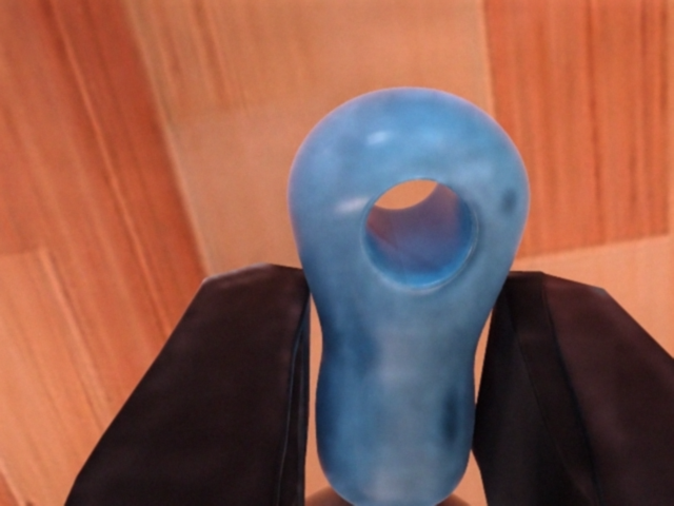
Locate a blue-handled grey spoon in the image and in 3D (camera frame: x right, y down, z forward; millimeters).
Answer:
[370, 284], at (3, 3, 70)

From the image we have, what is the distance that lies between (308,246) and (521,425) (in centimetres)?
2.5

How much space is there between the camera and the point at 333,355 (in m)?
0.078

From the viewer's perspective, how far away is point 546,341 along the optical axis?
0.072 meters

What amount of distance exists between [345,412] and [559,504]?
0.088 ft

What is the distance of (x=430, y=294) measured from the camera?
7.0 centimetres

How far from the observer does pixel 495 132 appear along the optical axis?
7.0cm

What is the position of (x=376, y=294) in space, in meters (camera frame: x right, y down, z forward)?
(0.004, 0.004, 0.070)

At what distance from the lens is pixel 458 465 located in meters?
0.083

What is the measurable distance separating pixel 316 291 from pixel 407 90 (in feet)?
0.067

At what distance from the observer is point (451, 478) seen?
8.3cm

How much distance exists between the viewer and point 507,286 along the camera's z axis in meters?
0.082

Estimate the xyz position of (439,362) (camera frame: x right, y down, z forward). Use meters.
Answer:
(0.010, 0.010, 0.075)

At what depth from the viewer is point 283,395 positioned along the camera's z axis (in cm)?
6.3
